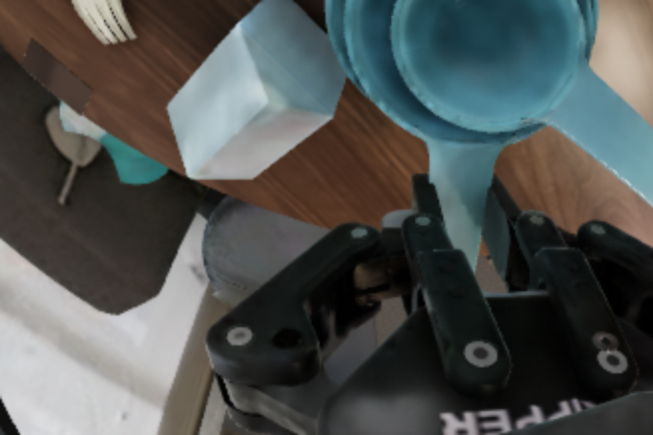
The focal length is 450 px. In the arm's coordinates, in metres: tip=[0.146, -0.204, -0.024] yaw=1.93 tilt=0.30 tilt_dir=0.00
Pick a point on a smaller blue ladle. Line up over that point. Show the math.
Smaller blue ladle: pixel (510, 72)
Where the gripper would land: (447, 113)
Error right in the image: about 0.018 m
Error up in the image: about 0.042 m
Image right, in the arm's axes = (cos(yaw), sin(yaw)) = (cos(1.93), sin(1.93)) = (-0.352, 0.936)
Image up, in the arm's axes = (-sin(yaw), cos(yaw)) = (-0.936, -0.352)
Move = error right * image right + error up * image up = 0.018 * (-0.352, 0.936) + 0.042 * (-0.936, -0.352) = (-0.046, 0.002) m
New position = tip + move = (0.146, -0.204) + (-0.046, 0.002) = (0.100, -0.202) m
Distance to move = sqrt((-0.046)^2 + 0.002^2) = 0.046 m
Lined up to begin with (within 0.02 m)? 0.046 >= 0.02, so no
